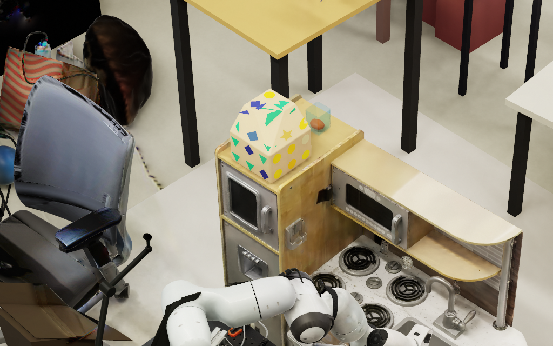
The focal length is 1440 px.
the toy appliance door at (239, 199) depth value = 4.54 m.
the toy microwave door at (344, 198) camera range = 4.53 m.
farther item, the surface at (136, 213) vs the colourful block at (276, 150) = The surface at (136, 213).
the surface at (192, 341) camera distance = 3.75 m.
